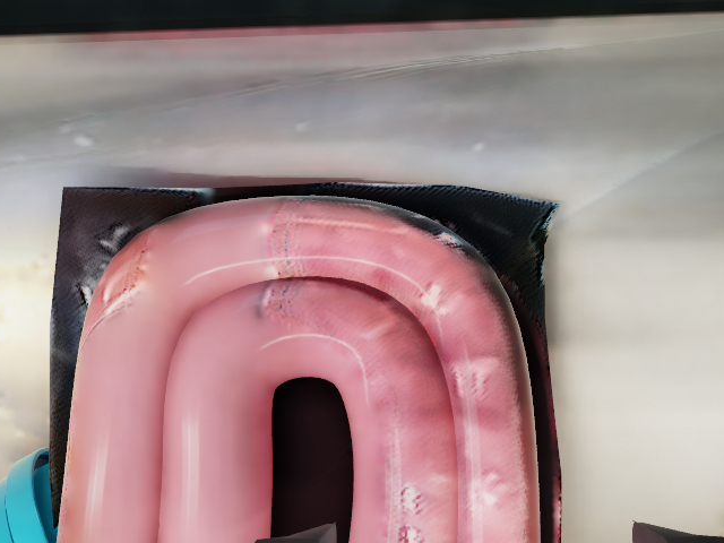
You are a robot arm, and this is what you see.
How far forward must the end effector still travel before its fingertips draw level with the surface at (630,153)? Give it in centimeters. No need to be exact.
4
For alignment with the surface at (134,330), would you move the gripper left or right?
left
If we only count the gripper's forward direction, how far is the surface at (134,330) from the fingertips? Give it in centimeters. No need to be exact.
1
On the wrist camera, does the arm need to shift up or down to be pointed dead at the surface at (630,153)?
up
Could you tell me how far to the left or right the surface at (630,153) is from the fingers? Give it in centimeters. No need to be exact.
4 to the right
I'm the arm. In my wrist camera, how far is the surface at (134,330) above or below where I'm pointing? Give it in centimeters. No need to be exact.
4 up
